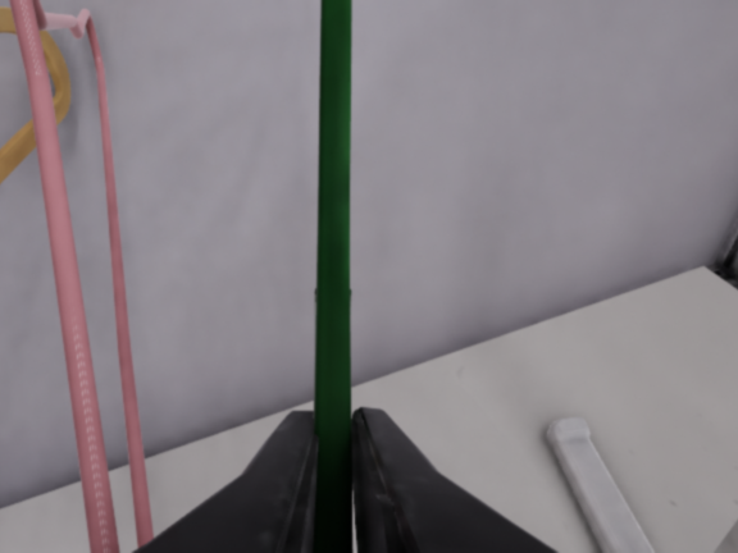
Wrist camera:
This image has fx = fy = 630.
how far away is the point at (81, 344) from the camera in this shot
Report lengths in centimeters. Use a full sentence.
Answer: From the lens, the point at (81, 344) is about 10.8 cm away.
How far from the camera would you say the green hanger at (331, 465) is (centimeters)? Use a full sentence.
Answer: As far as I can tell, the green hanger at (331, 465) is 9.5 cm from the camera.
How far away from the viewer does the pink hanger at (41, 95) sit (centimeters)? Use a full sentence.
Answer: In this image, the depth of the pink hanger at (41, 95) is roughly 12.4 cm.
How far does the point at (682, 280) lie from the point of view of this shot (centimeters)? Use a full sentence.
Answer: Along the camera's viewing axis, the point at (682, 280) is 77.5 cm out.
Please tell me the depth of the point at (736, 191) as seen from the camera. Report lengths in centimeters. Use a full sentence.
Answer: Along the camera's viewing axis, the point at (736, 191) is 78.1 cm out.
